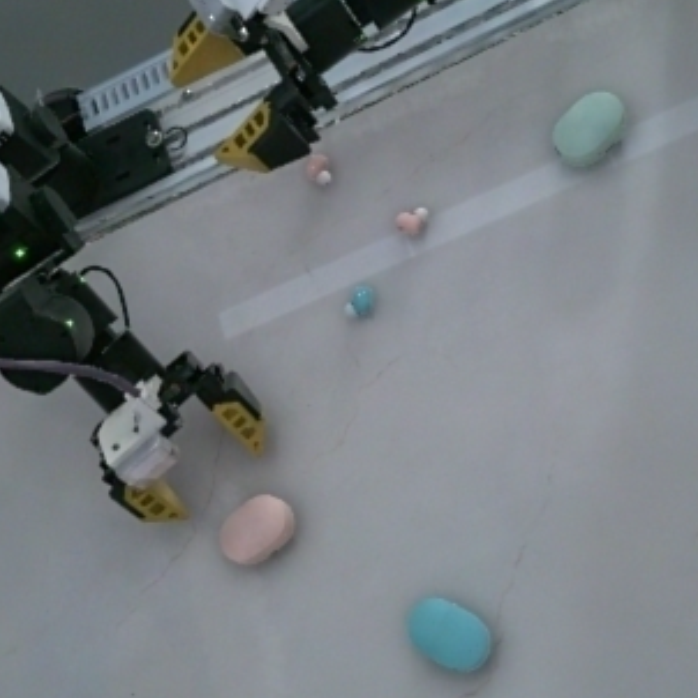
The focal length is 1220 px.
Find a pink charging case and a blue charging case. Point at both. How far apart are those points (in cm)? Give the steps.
Pink charging case: at (246, 525), depth ≈ 93.6 cm
Blue charging case: at (458, 645), depth ≈ 85.2 cm
Gap in the image plane ≈ 16.8 cm
Depth gap = 93.6 − 85.2 = 8.4 cm
Total distance = √(gap in the image plane² + depth gap²) = √(16.8² + 8.4²) = 18.8 cm
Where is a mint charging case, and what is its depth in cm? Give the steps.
Location: (602, 119)
Edges: (561, 157), (619, 99)
Span in the image = √((619 − 561)² + (157 − 99)²) = 82 px
Real span ≈ 6.1 cm
Distance = focal length × real span ÷ span in the image = 1220 × 6.1 ÷ 82 = 90.8 cm
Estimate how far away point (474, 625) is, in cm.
85.5
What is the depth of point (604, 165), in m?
0.946
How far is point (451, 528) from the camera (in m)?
0.907
